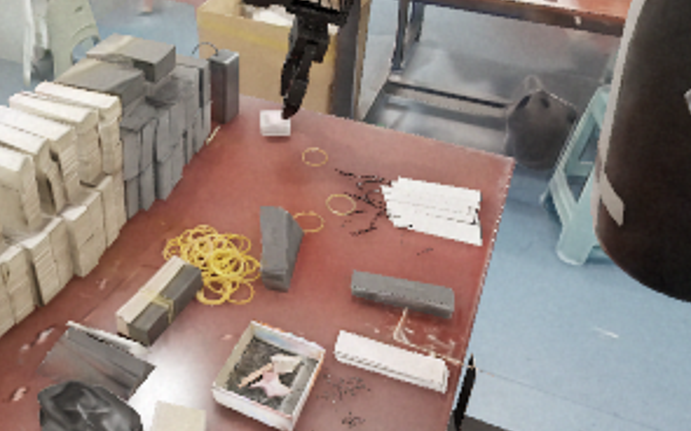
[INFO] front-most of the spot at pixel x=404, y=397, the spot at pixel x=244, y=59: The spot at pixel x=404, y=397
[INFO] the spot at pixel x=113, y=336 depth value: 89.0 cm
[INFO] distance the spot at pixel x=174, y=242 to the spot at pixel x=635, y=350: 141.6 cm
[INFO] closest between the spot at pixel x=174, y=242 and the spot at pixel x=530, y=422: The spot at pixel x=174, y=242
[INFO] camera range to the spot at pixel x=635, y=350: 205.9 cm
